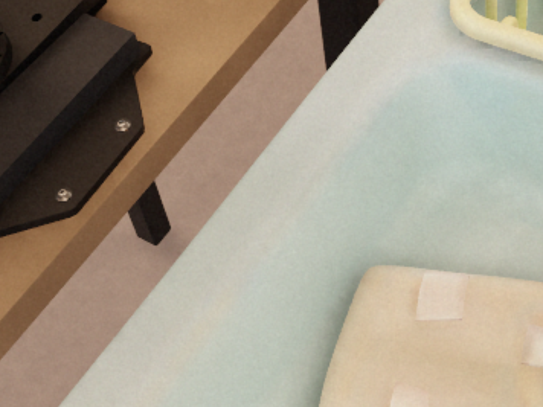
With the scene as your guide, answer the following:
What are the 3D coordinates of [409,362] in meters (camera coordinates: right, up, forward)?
(0.047, -0.054, 0.357)

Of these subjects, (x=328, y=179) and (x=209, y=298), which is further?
(x=328, y=179)

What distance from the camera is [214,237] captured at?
34.9 centimetres

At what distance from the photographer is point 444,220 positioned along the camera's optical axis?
0.41 meters

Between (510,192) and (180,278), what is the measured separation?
142 mm

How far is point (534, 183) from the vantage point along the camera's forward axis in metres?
0.40

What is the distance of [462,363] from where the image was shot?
0.35 meters

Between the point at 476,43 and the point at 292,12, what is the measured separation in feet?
0.74

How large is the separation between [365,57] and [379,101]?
22mm

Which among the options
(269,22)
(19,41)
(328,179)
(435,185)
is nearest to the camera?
(328,179)

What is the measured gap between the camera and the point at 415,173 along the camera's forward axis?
1.356 ft

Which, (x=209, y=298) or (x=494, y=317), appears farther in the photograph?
(x=494, y=317)

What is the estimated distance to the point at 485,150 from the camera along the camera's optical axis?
407 millimetres

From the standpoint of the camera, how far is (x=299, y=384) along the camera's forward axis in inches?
14.84

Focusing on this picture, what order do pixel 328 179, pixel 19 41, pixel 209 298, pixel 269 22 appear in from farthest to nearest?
pixel 269 22
pixel 19 41
pixel 328 179
pixel 209 298

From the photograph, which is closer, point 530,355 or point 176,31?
point 530,355

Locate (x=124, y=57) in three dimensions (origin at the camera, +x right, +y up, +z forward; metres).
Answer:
(-0.077, 0.077, 0.547)

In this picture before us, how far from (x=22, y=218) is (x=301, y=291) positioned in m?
0.19

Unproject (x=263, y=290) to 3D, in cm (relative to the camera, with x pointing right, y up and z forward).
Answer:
(-0.3, -2.9, 34.6)

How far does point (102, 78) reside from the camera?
1.765ft

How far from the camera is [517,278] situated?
0.39 metres

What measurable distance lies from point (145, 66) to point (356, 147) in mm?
224

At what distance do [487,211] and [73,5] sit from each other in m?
0.26
